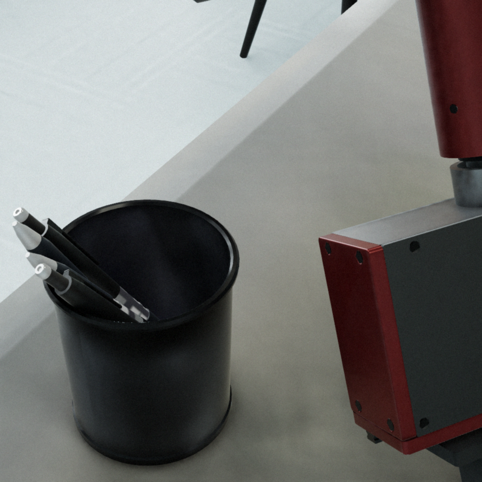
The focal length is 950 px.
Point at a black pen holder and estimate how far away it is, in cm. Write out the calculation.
Position in the image: (125, 418)
Edge pixels: (130, 464), (144, 199)
Span in the image = sqrt((144 - 130)^2 + (464 - 199)^2) = 265 px
Actual span ≈ 12.8 cm
Distance from the camera = focal length * actual span / span in the image = 950 * 12.8 / 265 = 45.9 cm
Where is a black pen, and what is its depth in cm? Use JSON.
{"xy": [80, 290], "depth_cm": 39.8}
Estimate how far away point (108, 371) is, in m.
0.420
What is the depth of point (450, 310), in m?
0.362
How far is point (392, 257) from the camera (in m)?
0.350
